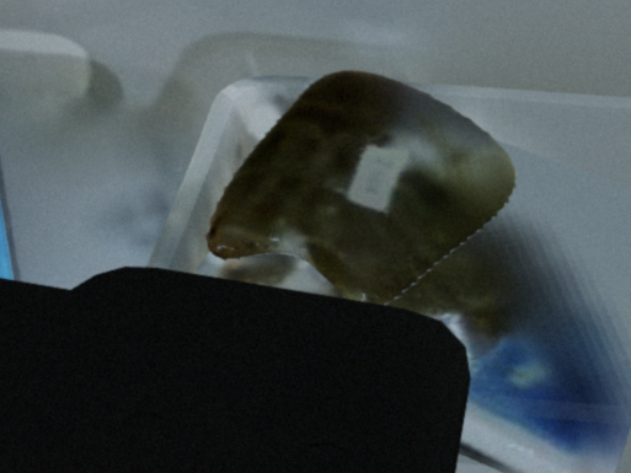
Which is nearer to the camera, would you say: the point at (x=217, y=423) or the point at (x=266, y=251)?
The point at (x=217, y=423).
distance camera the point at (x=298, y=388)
158mm.
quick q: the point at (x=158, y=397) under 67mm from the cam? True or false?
False.
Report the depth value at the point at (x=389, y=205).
410mm.
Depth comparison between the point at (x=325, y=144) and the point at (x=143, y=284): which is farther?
The point at (x=325, y=144).
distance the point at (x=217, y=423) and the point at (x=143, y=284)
21mm.
